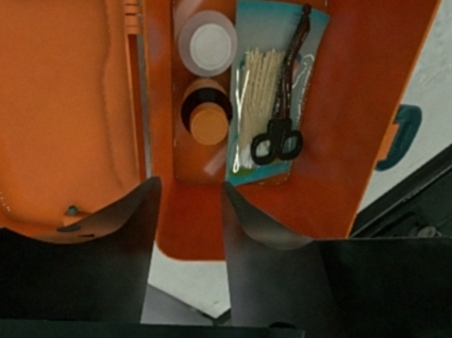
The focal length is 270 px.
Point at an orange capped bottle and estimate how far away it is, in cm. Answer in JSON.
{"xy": [203, 128], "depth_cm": 19.8}
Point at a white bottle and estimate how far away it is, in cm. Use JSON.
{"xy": [213, 50], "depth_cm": 17.1}
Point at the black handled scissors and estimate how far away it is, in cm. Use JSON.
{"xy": [277, 141], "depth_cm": 27.8}
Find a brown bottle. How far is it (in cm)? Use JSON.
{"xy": [206, 90], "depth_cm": 21.6}
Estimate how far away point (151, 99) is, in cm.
16.4
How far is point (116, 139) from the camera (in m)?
0.20
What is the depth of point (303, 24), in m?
0.23
